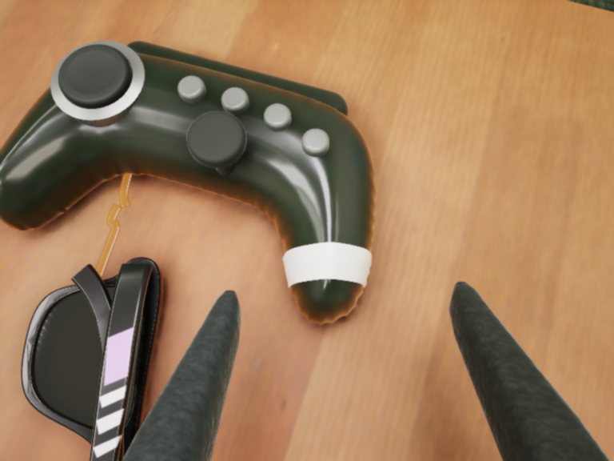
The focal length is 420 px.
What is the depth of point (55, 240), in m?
0.18
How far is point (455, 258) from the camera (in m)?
0.18
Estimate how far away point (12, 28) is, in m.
0.22
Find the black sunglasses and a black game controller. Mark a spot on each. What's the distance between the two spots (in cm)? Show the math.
Black sunglasses: pixel (84, 366), depth: about 16.6 cm
Black game controller: pixel (253, 127), depth: about 16.3 cm
Offset across the image: about 11.4 cm
Depth offset = 16.6 - 16.3 = 0.3 cm
Straight-line distance = sqrt(offset across the image^2 + depth offset^2) = sqrt(11.4^2 + 0.3^2) = 11.4 cm
